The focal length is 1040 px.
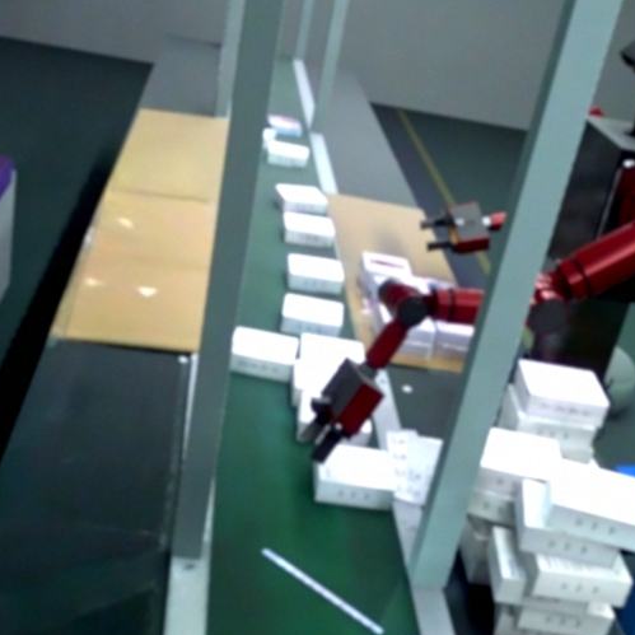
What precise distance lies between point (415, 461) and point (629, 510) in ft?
1.851

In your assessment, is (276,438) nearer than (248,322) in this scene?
Yes

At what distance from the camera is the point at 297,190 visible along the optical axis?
3210 millimetres

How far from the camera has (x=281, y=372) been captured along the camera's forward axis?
2.115 meters

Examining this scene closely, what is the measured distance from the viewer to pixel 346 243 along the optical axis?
294.8cm

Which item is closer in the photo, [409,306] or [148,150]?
[409,306]

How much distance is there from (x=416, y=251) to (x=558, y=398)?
137.4cm

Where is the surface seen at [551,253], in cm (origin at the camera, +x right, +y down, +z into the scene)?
(53.1, -14.4, 234.8)

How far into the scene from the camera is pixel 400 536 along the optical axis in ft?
5.512

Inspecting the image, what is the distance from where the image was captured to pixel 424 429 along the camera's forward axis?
2.048m

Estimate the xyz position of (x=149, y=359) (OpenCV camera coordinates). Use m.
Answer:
(-0.339, 0.085, 2.108)

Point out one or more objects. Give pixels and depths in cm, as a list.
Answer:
- small white box (306, 316): 233.8 cm

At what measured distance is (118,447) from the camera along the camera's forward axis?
1.789 m

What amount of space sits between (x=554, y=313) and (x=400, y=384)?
19.94 inches

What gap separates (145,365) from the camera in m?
2.080

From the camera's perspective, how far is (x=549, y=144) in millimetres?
1297

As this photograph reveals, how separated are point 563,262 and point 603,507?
1.846 ft

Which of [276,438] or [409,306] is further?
[276,438]
